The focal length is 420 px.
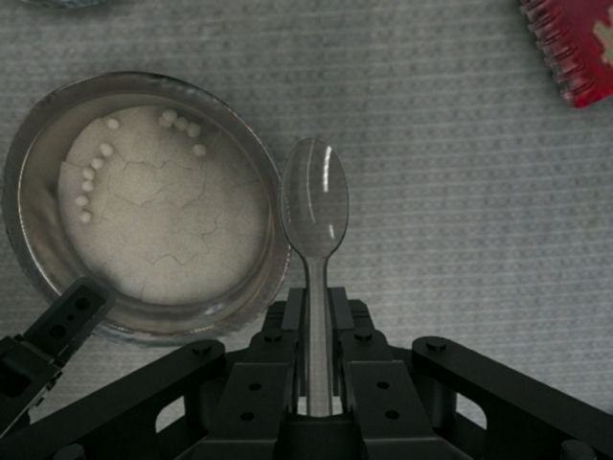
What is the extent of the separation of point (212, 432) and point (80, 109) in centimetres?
16.9

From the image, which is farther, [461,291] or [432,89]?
[461,291]

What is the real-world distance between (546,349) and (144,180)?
0.828ft

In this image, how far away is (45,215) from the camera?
0.212 meters

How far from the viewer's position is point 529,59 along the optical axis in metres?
0.207

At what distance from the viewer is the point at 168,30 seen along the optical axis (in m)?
0.206

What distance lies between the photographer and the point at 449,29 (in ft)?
0.667

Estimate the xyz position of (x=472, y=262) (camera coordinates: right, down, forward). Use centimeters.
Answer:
(9.5, 1.8, 24.1)

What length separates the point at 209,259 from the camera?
0.225 metres

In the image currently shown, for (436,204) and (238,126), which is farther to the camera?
(436,204)

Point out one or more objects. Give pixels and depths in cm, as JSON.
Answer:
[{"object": "steel bowl", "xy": [116, 93], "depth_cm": 17.9}]

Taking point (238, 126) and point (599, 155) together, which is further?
point (599, 155)

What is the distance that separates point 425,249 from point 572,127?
0.096 m

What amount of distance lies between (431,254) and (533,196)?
6.2 cm

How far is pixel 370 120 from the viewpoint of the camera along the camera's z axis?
218 mm

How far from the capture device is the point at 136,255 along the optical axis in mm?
224

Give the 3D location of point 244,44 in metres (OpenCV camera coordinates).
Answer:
(-0.030, -0.091, 0.207)

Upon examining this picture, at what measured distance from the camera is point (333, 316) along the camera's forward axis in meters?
0.129
